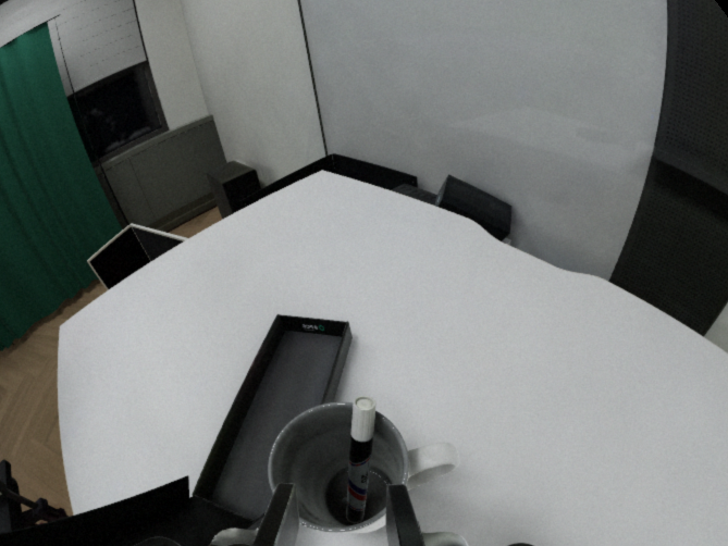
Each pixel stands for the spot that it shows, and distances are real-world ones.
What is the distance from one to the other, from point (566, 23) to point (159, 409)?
979 millimetres

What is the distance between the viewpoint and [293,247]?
56.7 cm

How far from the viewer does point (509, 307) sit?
39.8 cm

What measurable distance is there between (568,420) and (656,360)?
17.9cm

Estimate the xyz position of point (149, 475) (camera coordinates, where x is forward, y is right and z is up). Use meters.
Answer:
(0.253, -0.246, -0.234)

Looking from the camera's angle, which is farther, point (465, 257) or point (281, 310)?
point (465, 257)

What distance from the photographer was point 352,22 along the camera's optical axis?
81.3cm

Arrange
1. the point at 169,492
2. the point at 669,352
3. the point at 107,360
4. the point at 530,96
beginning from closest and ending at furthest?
the point at 169,492, the point at 669,352, the point at 107,360, the point at 530,96

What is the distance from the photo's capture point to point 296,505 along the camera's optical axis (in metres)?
0.090

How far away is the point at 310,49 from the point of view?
3.349 feet

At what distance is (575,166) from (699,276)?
398mm

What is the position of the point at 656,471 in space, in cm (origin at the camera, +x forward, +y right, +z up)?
(18.6, 31.6, -20.6)

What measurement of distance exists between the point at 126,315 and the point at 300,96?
3.833 ft

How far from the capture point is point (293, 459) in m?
0.187

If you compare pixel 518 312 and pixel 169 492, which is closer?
pixel 169 492

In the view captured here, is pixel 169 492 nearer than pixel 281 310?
Yes

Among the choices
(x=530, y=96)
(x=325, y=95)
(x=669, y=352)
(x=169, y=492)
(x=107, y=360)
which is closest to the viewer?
(x=169, y=492)

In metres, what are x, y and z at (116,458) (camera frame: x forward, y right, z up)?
(0.265, -0.311, -0.234)

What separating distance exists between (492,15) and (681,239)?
0.651 meters

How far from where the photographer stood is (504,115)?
667 mm

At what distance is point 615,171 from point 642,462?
58.4 centimetres

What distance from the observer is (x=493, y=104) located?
671mm

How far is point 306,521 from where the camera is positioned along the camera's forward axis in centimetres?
13.3
